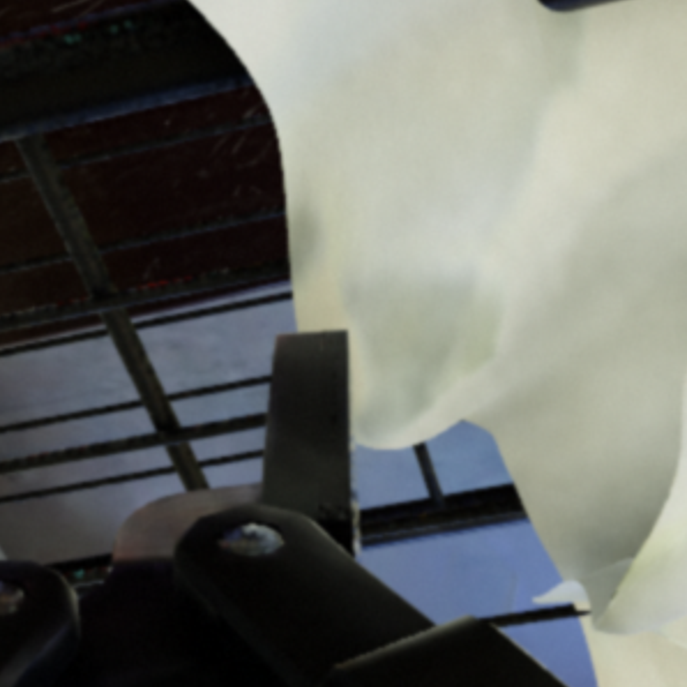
Measured from the camera, the surface at (561, 346) is 25 cm away.
The surface at (466, 77) sits 21 cm from the camera.
Judging by eye, the surface at (565, 353) is 25 cm from the camera.
